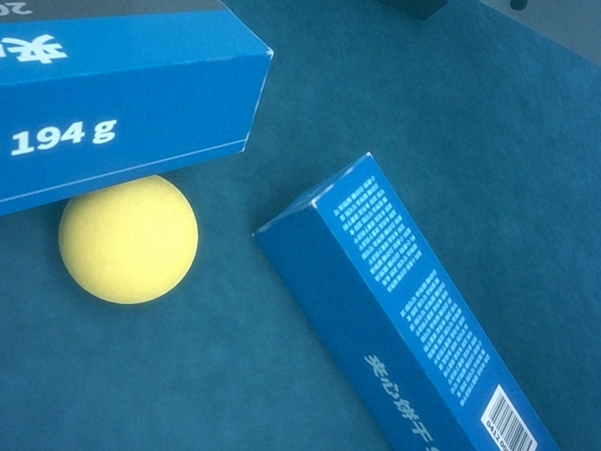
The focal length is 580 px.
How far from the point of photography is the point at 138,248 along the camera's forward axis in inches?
7.63

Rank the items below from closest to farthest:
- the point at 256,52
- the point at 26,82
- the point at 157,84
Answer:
the point at 26,82 < the point at 157,84 < the point at 256,52

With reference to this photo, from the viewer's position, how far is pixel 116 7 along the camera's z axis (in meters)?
0.19

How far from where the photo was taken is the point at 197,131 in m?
0.21

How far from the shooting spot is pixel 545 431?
280 millimetres

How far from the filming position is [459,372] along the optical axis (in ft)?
0.84

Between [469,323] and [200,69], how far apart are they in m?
0.17

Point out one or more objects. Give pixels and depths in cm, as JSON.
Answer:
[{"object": "blue oreo box", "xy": [421, 333], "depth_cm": 24.9}, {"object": "yellow ball", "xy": [136, 238], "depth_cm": 19.3}]

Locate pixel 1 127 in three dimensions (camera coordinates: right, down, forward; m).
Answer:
(-0.078, -0.026, 0.151)

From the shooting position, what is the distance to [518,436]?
0.874 feet

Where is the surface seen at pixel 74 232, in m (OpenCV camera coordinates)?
(-0.076, 0.003, 0.195)

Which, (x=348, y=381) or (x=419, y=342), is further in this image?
(x=348, y=381)

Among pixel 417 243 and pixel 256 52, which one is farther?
pixel 417 243

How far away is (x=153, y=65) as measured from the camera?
0.567ft

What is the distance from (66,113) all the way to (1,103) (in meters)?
0.02

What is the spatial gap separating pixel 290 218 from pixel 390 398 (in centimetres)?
9.6

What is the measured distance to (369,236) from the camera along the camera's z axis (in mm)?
248

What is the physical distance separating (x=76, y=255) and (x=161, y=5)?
0.295ft
